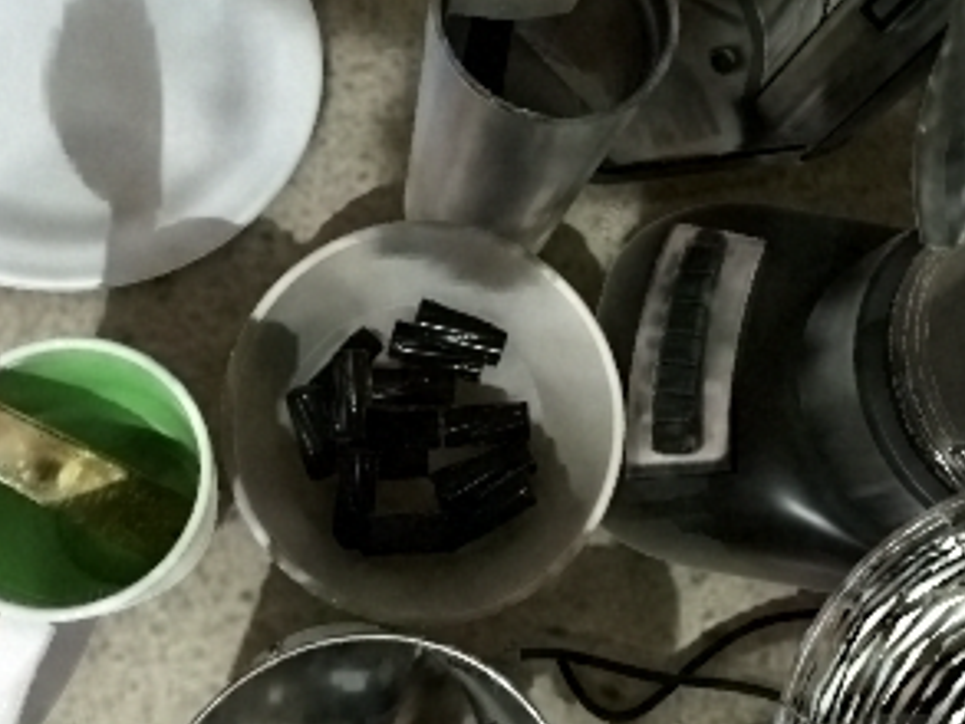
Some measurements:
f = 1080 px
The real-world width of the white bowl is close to 6 inches.
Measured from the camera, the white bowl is 18 inches away.
